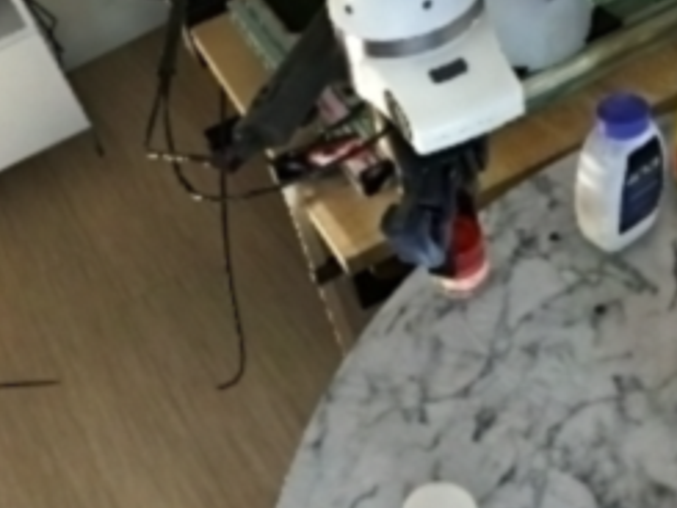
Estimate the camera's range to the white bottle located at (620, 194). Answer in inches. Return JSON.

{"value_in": 26.3}

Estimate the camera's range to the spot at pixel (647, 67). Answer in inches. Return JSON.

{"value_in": 36.2}

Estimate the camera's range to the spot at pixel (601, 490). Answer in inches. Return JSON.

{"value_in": 23.0}

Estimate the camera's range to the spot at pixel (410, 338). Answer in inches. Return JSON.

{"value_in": 28.0}

